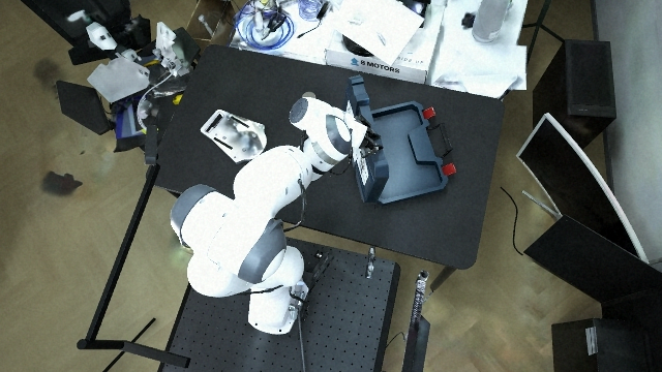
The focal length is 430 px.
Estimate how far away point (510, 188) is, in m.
2.318
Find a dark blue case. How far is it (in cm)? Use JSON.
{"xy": [411, 145], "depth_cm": 163.0}
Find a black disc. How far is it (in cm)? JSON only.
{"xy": [353, 49], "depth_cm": 171.0}
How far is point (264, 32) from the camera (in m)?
1.946
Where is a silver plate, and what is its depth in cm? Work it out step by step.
Location: (248, 141)
Endpoints: (222, 150), (250, 119)
Apparent size = sqrt((250 - 222)^2 + (150 - 119)^2) = 42 px
Physical size: about 16.6 cm
Distance from the camera = focal length * physical size / apparent size = 430 * 16.6 / 42 = 170.0 cm
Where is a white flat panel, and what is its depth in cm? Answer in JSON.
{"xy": [381, 28], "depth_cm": 166.0}
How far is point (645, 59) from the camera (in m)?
2.031
